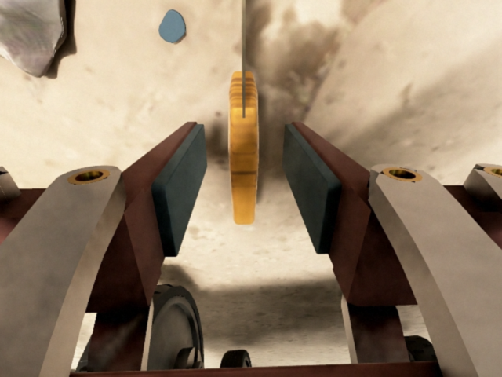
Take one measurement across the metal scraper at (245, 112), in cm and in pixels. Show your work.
Physical size ~ 1.2 cm
Opposite edges: (228, 112), (258, 112)
Size in the image = 258 - 228 = 30 px
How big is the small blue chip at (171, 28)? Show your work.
Physical size ~ 1.3 cm
Opposite edges: (165, 40), (180, 13)
Size in the image = sqrt((180 - 165)**2 + (40 - 13)**2) = 31 px
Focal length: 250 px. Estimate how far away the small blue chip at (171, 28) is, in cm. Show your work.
Depth = focal length * physical size / size in the image = 250 * 1.3 / 31 = 10.5 cm
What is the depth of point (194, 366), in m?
0.232
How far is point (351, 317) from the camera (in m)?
0.048
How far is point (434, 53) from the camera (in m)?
0.125
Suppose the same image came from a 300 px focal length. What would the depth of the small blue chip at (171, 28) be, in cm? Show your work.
Depth = focal length * physical size / size in the image = 300 * 1.3 / 31 = 12.6 cm
